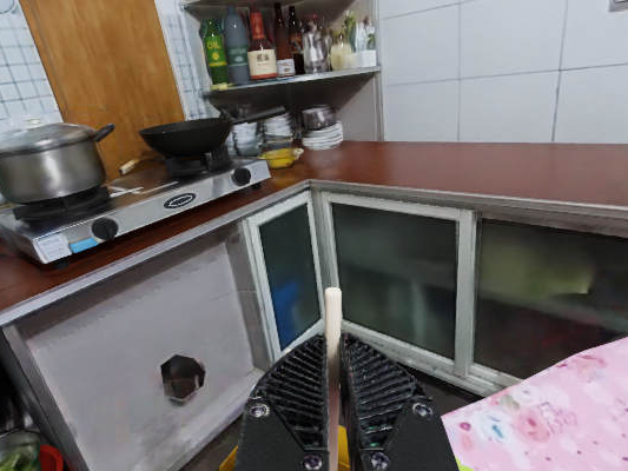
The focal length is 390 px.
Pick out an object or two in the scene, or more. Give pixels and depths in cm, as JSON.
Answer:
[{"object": "narrow cupboard door", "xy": [304, 300], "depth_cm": 148.9}]

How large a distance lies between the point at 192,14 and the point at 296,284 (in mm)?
1145

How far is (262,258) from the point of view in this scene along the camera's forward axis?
49.74 inches

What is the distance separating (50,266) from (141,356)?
0.353 metres

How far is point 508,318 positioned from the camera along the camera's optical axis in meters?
1.121

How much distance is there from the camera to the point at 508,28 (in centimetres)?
133.0

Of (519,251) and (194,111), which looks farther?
(194,111)

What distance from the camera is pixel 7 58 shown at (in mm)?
1161

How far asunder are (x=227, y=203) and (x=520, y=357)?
98.1cm

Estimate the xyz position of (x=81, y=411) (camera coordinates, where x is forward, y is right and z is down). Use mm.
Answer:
(1004, -593, 450)

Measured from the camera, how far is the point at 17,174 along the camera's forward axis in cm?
92.4

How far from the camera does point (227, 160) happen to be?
1370mm

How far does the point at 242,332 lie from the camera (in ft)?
4.584

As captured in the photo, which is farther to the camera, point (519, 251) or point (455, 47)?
point (455, 47)

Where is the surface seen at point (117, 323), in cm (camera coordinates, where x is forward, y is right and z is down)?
(103.6, -51.9, 23.2)

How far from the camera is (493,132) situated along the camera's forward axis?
1.482 metres

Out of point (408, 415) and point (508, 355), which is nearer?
point (408, 415)

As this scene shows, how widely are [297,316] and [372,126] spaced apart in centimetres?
92.1
